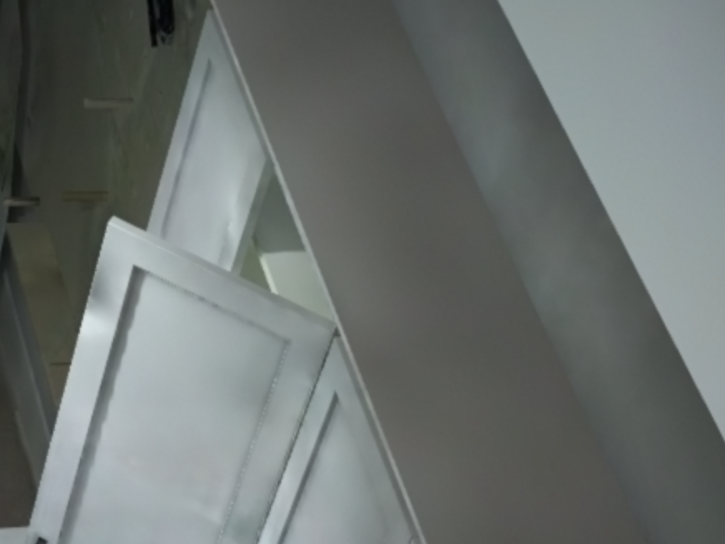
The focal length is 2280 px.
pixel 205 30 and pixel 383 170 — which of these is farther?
pixel 205 30

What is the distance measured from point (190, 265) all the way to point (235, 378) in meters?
0.221

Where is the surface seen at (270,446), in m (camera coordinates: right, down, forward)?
(-0.147, 0.277, 3.621)

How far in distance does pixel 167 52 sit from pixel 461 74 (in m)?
1.491

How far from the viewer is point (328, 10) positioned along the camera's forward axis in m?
3.931

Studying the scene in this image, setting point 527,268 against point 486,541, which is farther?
point 527,268

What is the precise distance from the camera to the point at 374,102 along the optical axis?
378.2cm

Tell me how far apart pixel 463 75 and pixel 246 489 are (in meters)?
0.762

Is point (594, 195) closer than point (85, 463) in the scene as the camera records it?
Yes

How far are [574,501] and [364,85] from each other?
901mm

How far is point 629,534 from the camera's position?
10.580 feet

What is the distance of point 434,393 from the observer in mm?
3325

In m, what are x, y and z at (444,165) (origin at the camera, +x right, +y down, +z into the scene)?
(0.134, -0.173, 3.712)

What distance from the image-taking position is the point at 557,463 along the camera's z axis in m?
3.289

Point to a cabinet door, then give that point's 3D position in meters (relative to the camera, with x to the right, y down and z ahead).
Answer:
(173, 499), at (-0.314, 0.379, 3.790)

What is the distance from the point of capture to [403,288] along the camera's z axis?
347.0 cm

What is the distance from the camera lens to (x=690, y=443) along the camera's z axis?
3.103 m

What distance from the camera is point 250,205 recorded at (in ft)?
12.286
